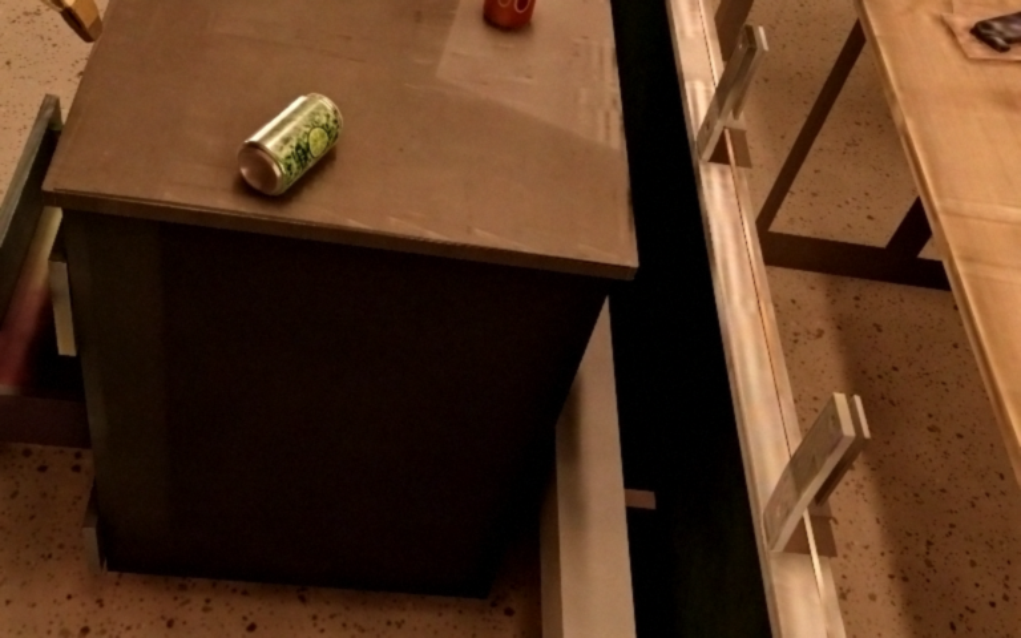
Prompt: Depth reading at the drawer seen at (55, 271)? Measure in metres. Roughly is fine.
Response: About 1.3 m.

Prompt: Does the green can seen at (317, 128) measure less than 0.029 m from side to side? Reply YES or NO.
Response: NO.

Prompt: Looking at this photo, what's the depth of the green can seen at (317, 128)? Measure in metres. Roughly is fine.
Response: About 1.2 m.

